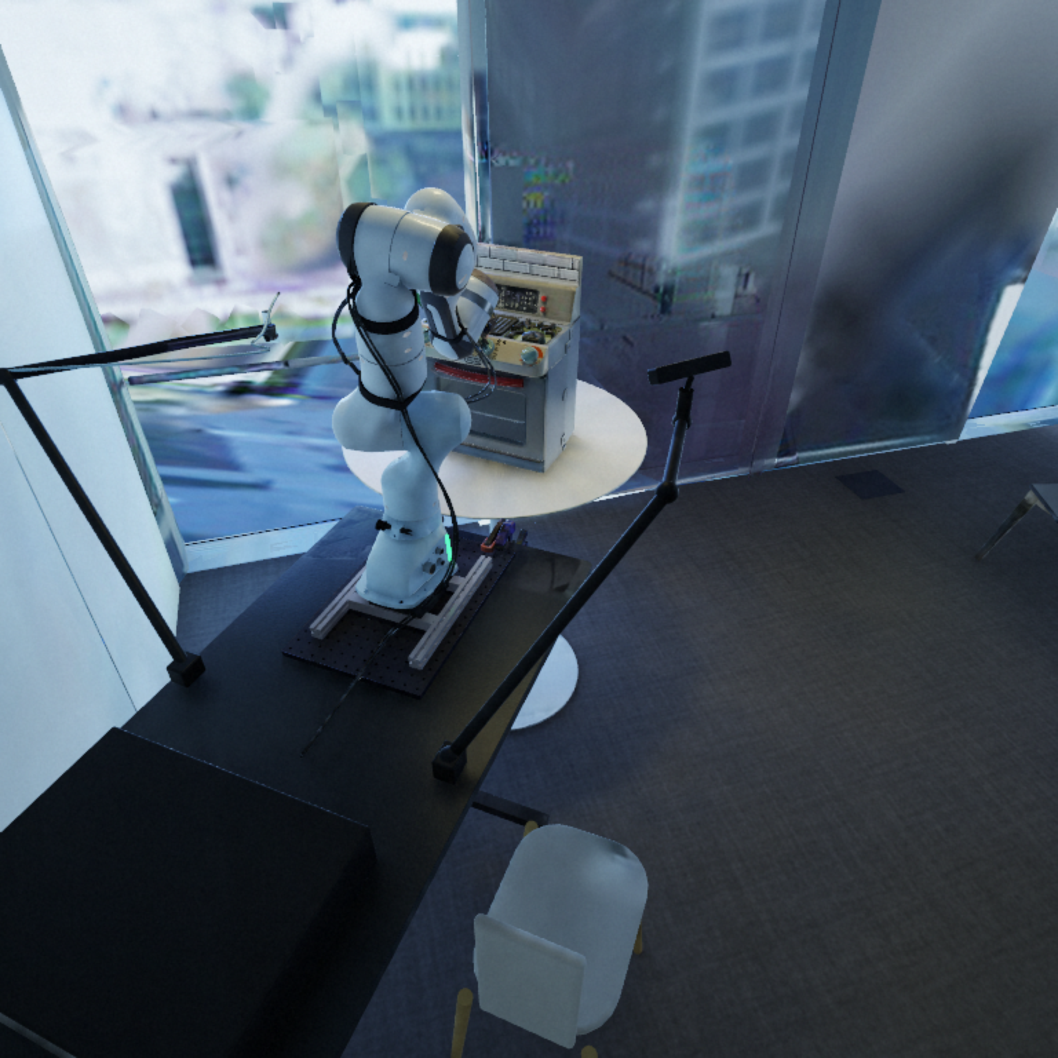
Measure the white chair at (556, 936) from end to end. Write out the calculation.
Real size ≈ 45.4 cm
Opposite edges: (516, 1024), (602, 837)
Size in the image = sqrt((602 - 516)^2 + (1024 - 837)^2) = 206 px
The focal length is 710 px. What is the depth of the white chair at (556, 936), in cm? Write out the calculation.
Depth = focal length * real size / size in the image = 710 * 45.4 / 206 = 156.5 cm
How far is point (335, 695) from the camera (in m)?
1.31
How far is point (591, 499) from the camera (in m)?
1.88
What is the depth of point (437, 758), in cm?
114.1
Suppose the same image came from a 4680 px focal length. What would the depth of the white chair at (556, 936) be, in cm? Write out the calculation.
Depth = focal length * real size / size in the image = 4680 * 45.4 / 206 = 1031.4 cm
